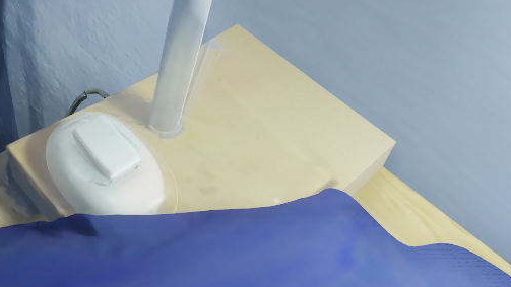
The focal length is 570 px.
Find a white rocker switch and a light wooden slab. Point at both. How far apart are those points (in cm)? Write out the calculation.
White rocker switch: at (106, 142), depth: about 27.7 cm
Light wooden slab: at (217, 92), depth: about 34.9 cm
Offset in the image plane: about 6.1 cm
Depth offset = 34.9 - 27.7 = 7.2 cm
Total distance = sqrt(offset in the image plane^2 + depth offset^2) = sqrt(6.1^2 + 7.2^2) = 9.4 cm
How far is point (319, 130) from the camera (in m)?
0.336
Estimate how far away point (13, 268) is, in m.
0.259
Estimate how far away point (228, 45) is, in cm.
37.9
